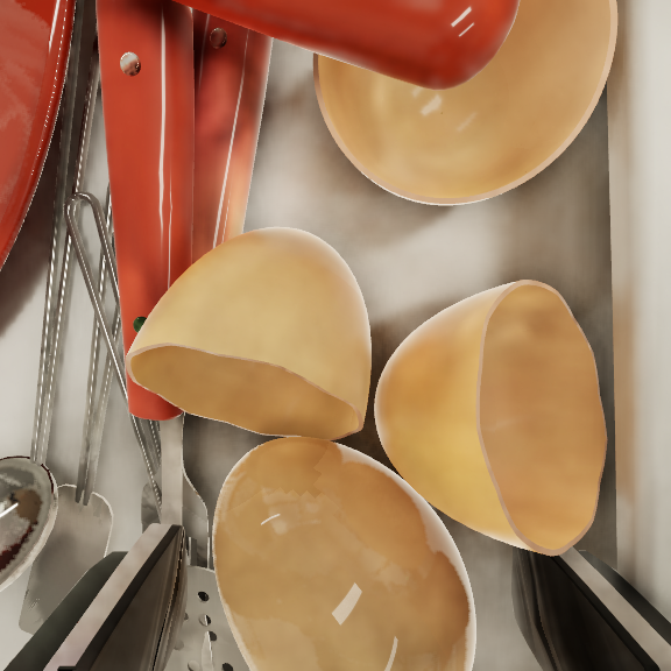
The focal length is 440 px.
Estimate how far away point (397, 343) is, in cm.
10.6
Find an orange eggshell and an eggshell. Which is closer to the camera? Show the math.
Orange eggshell: at (538, 423), depth ~ 9.4 cm
Eggshell: at (227, 325), depth ~ 6.6 cm
Comparison: 6.6 < 9.4
Closer: eggshell
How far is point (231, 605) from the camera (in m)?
0.077
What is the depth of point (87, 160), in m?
0.114
